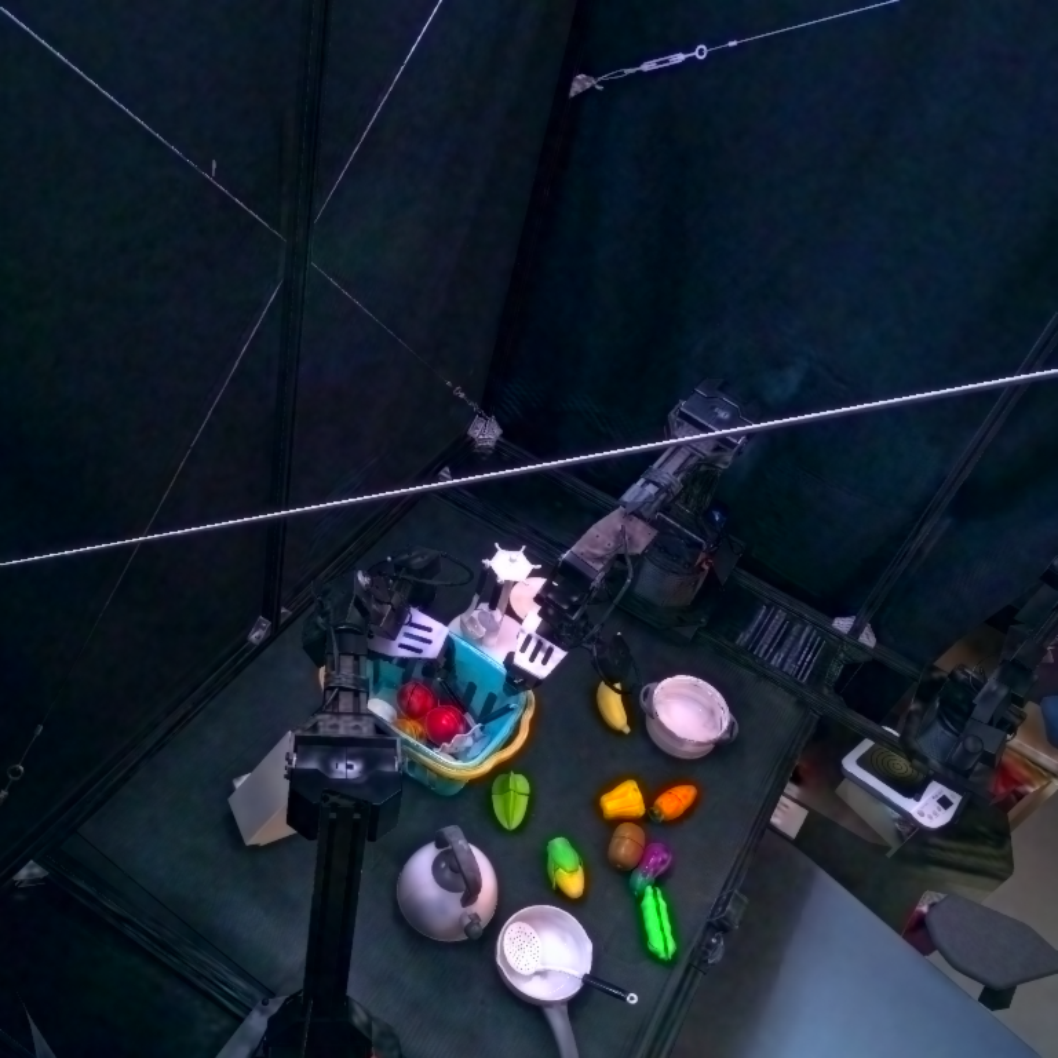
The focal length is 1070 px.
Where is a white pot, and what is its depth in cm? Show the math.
Location: (672, 714)
Opposite edges: (668, 677), (705, 754)
Span in the image = sqrt((705 - 668)^2 + (754 - 677)^2) = 85 px
Physical span ≈ 12.4 cm
Distance = focal length * physical span / span in the image = 1070 * 12.4 / 85 = 156.1 cm
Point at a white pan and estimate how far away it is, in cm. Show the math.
Location: (564, 934)
Opposite edges: (498, 973), (582, 985)
Span in the image = sqrt((582 - 498)^2 + (985 - 973)^2) = 85 px
Physical span ≈ 10.0 cm
Distance = focal length * physical span / span in the image = 1070 * 10.0 / 85 = 125.9 cm
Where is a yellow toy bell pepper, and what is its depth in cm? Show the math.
Location: (626, 805)
Opposite edges: (602, 805), (640, 794)
Span in the image = sqrt((640 - 602)^2 + (805 - 794)^2) = 40 px
Physical span ≈ 5.4 cm
Distance = focal length * physical span / span in the image = 1070 * 5.4 / 40 = 144.4 cm
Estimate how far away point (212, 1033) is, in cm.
117.7
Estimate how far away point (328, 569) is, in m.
1.650
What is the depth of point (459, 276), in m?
1.558
